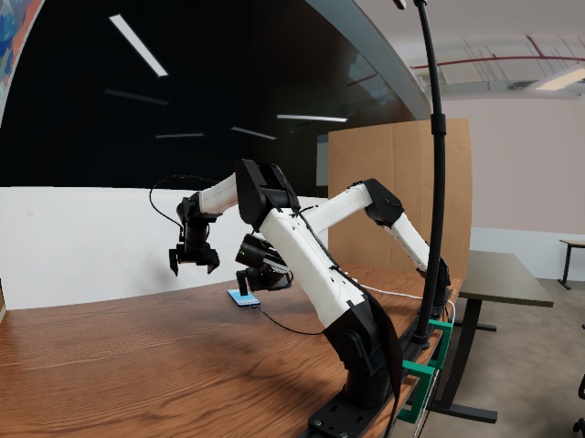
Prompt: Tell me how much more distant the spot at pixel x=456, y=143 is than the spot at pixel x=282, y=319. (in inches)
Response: 15.0 inches

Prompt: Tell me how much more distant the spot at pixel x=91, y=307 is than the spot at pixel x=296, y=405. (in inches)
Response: 10.2 inches

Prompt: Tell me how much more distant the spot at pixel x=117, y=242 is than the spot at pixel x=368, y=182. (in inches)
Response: 5.1 inches

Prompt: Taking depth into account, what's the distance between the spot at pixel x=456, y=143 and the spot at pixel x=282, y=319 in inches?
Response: 44.5 inches

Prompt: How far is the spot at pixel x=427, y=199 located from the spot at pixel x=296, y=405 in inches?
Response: 45.6 inches

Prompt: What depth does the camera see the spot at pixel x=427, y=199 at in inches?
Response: 47.6 inches

